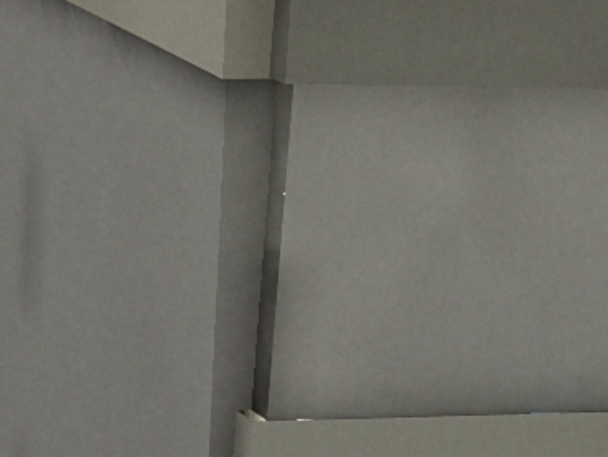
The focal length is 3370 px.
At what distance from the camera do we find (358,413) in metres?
3.68

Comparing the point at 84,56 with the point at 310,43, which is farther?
the point at 84,56

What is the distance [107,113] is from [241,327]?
414 millimetres

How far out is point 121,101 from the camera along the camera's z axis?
389.8 cm

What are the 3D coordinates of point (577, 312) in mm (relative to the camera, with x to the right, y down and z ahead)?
(306, 94, 3757)

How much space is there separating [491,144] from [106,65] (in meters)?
0.53

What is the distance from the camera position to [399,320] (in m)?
3.67

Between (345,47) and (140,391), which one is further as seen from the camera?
(140,391)

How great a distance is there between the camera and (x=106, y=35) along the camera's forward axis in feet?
12.92

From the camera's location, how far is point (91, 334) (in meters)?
4.03

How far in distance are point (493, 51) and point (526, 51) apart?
40mm

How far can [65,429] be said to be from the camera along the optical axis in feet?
13.56

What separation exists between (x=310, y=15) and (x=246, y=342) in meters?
0.37

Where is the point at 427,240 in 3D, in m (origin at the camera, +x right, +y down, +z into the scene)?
(0.134, 0.013, 3.663)

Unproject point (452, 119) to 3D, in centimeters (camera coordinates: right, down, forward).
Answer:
(16.1, -11.8, 364.2)

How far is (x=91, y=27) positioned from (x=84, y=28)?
25 millimetres

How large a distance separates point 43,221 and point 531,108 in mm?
776

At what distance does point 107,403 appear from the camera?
156.64 inches

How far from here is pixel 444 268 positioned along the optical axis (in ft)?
12.07

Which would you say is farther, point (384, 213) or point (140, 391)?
point (140, 391)

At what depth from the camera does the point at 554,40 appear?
366.1 cm
